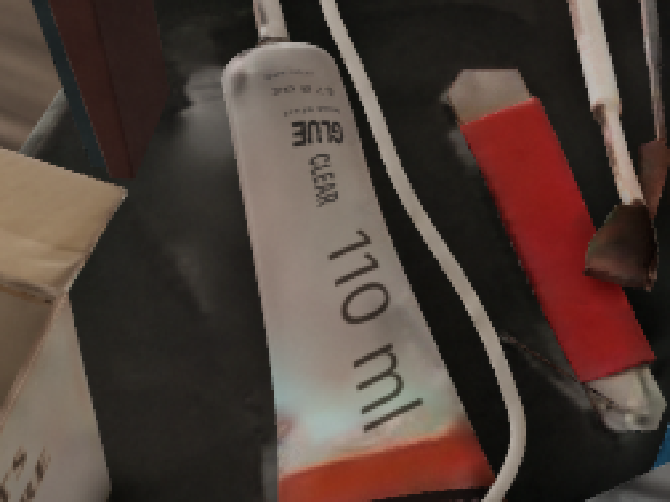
The white glue tube at (x=336, y=402): less than 40 inches from camera? (Y/N) Y.
How far is the spot at pixel (x=620, y=205) from the white glue tube at (x=336, y=402)? Report lengths in inches. 3.7
Let me know the depth of the spot at pixel (x=349, y=442). Report lengths in inches. 17.5
How far back from the lens is the spot at pixel (x=280, y=328)? Report lengths in inches. 18.2
For this image, determine the depth of the spot at pixel (x=81, y=418). Report lengths in inches. 16.2
